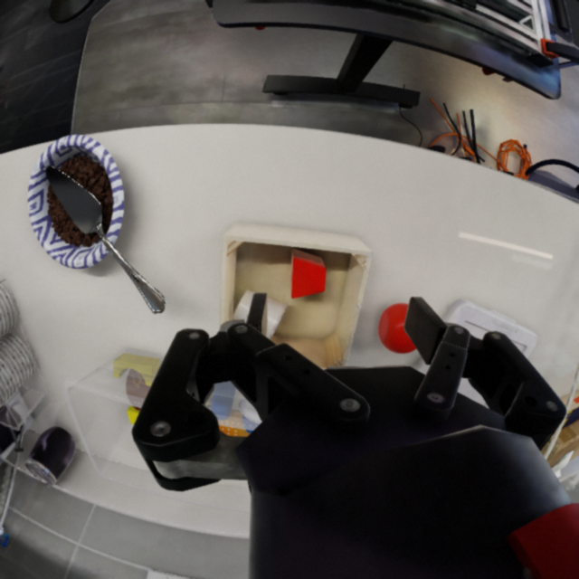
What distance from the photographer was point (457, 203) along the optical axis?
0.298 m

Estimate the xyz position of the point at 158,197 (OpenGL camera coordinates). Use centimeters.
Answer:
(-14.3, 10.1, -29.5)

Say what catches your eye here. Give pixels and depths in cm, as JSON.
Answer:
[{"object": "blue patterned paper bowl", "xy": [106, 175], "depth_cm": 26.8}, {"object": "metal cake server", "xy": [76, 202], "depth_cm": 26.3}, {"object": "dark purple tumbler", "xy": [52, 441], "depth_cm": 39.5}]

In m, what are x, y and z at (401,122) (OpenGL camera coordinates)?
(0.444, 0.664, -1.000)

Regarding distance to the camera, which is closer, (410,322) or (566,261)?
(410,322)

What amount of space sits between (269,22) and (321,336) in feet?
1.414

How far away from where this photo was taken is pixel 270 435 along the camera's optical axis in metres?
0.072

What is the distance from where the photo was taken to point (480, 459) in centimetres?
3.5

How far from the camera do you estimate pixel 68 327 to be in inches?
14.01

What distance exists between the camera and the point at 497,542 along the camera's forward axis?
2.2cm

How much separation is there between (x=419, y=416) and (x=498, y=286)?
1.190 feet

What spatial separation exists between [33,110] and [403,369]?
178.5 centimetres

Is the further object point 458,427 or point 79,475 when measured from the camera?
point 79,475

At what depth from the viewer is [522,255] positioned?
0.320m

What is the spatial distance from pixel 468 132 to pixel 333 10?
102.0 cm

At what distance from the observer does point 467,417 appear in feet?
0.244

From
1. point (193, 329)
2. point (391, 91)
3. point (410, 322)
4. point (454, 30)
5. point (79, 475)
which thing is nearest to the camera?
point (193, 329)

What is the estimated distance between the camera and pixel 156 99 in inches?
37.39
